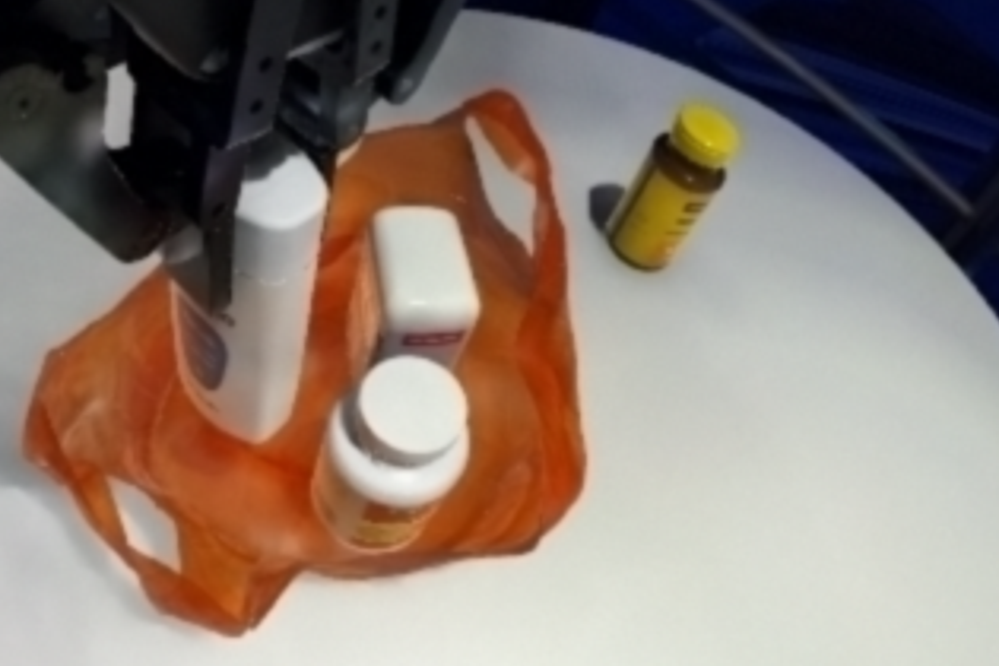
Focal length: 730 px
- How much jaw opening does the brown bottle located at (661, 195) require?
1: 0.084 m
2: 0.048 m
- 2
- Okay, the white shampoo bottle located at (248, 337) versus the brown bottle located at (661, 195): which one's closer to the camera?
1: the brown bottle
2: the white shampoo bottle
- 2
- Next, the distance between the white shampoo bottle located at (248, 337) and the brown bottle located at (661, 195).
1: 0.295 m
2: 0.171 m
- 1
